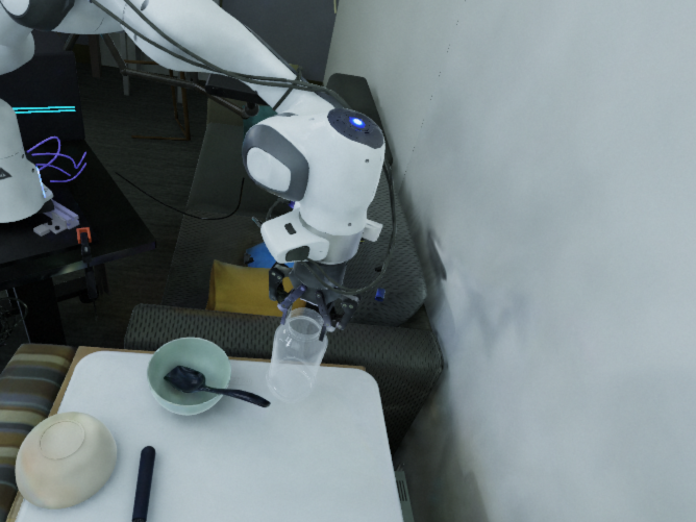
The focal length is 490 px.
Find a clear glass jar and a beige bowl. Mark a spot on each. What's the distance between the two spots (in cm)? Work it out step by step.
Clear glass jar: at (301, 366), depth ≈ 76.8 cm
Beige bowl: at (45, 461), depth ≈ 71.7 cm
Gap across the image ≈ 39.9 cm
Depth gap = 76.8 - 71.7 = 5.1 cm
Total distance = √(gap across the image² + depth gap²) = √(39.9² + 5.1²) = 40.2 cm
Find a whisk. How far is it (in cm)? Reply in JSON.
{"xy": [150, 456], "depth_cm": 79.6}
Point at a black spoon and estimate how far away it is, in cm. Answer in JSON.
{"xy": [175, 377], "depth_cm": 92.2}
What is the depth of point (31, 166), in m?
1.047
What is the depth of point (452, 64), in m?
1.338
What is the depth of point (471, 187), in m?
1.152
